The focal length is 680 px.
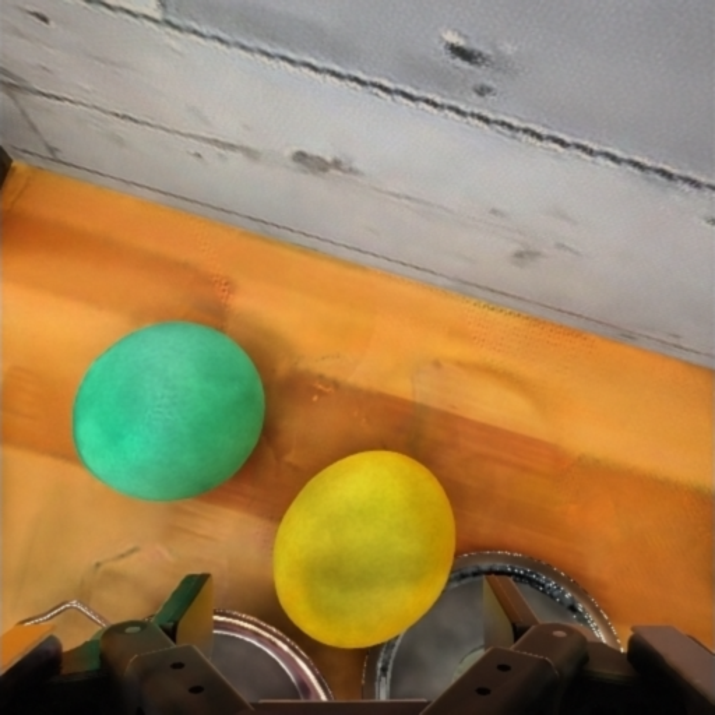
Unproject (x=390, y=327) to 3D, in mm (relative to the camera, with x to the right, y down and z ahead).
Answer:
(14, -12, 280)

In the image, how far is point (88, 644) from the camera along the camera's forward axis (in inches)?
5.63

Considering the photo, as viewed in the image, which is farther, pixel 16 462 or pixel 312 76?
pixel 16 462

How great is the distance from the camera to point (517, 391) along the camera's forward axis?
0.278 m

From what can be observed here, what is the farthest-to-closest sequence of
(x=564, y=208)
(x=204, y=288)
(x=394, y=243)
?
(x=204, y=288), (x=394, y=243), (x=564, y=208)

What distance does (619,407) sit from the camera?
28.0cm

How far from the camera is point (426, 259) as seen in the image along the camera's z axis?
260 millimetres

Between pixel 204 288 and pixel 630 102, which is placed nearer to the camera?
pixel 630 102

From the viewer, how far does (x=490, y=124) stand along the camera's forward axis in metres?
0.169

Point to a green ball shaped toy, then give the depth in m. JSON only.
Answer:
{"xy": [147, 441], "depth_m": 0.208}

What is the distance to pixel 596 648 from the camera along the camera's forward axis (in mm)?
141

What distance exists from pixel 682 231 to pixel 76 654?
0.184 meters

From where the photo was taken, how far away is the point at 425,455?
270mm

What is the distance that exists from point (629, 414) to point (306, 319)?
138mm

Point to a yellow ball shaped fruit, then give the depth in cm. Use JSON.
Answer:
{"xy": [367, 536], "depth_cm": 20.3}

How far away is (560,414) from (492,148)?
0.135 metres

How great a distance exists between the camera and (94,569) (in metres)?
0.253

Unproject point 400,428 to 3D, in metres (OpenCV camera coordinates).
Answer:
(0.017, 0.028, 0.272)

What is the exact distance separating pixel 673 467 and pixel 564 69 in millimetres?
190
